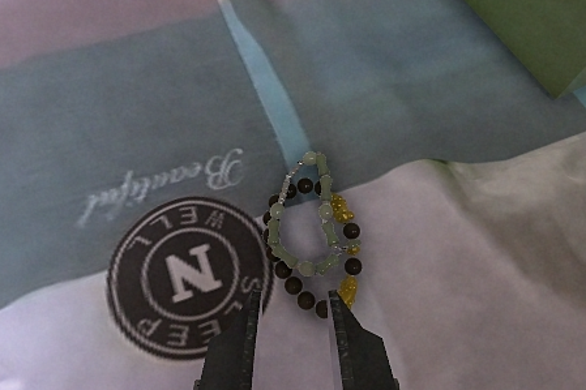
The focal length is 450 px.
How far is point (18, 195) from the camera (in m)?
0.248
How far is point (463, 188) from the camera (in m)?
0.246
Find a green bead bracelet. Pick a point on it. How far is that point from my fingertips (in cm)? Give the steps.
Where the fingertips would meet: at (294, 297), depth ≈ 17.0 cm
Green bead bracelet: at (329, 231), depth ≈ 22.9 cm
Forward = object depth - fingertip depth = 22.9 - 17.0 = 5.9 cm
Right of the fingertips ≈ 1.9 cm
Down from the fingertips ≈ -1.7 cm
Straight-line distance = sqrt(forward^2 + right^2 + down^2) = sqrt(5.9^2 + 1.9^2 + (-1.7)^2) = 6.4 cm
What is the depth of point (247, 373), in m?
0.119
